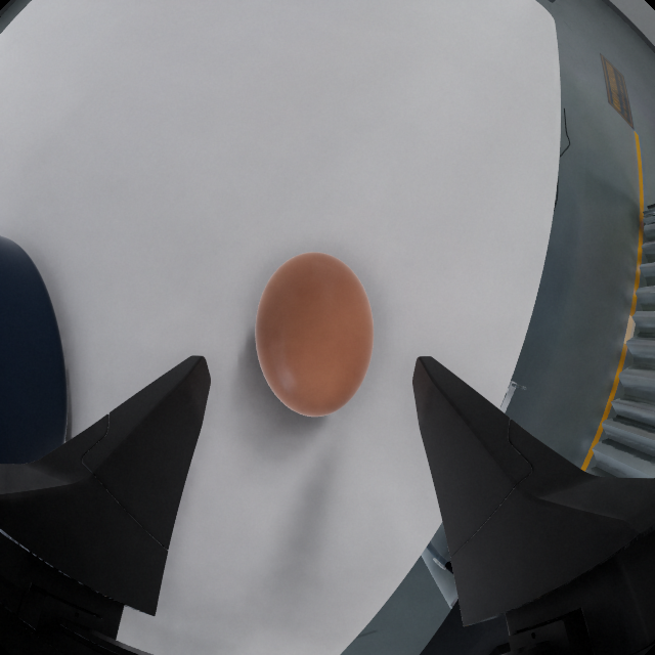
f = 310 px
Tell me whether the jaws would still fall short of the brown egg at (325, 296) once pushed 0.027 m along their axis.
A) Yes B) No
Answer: B) No
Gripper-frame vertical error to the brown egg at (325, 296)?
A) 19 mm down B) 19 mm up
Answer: B) 19 mm up
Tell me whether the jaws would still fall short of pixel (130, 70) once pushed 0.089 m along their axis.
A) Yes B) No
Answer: A) Yes
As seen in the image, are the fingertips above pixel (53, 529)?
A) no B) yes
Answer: B) yes
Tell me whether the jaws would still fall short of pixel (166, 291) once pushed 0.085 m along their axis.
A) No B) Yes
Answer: A) No
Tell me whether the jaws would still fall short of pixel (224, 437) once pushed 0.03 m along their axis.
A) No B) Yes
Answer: A) No
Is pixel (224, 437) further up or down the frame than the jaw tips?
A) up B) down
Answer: B) down
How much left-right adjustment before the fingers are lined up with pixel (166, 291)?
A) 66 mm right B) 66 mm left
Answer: B) 66 mm left
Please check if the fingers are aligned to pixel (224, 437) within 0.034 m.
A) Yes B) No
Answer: B) No
